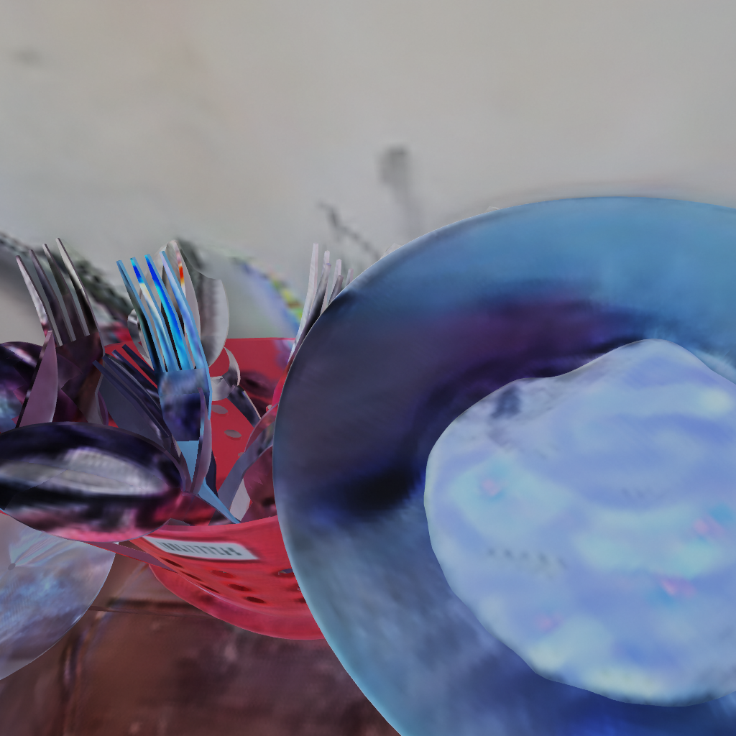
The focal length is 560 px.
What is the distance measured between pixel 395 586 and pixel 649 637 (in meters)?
0.047

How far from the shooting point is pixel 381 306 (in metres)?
0.156

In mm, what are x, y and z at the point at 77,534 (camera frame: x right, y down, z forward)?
(-86, 49, 165)

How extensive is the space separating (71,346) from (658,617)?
0.214 metres

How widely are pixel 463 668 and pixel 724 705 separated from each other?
44 mm

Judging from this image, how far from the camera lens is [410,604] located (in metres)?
0.107

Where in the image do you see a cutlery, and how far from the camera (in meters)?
[72,484], 0.170 meters

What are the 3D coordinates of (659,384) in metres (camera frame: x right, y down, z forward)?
(0.071, 0.004, 0.137)

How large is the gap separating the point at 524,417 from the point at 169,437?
0.139 metres

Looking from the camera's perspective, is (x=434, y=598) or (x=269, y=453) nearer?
(x=434, y=598)

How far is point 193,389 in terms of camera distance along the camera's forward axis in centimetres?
18.6

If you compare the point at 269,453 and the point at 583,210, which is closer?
the point at 583,210

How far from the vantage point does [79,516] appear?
0.552 feet

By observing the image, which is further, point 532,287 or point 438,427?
point 532,287

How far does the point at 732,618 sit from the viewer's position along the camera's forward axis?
10.2cm

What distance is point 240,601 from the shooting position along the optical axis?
0.244 m

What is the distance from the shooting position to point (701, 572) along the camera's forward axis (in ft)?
0.352

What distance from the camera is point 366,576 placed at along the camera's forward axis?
0.109 metres
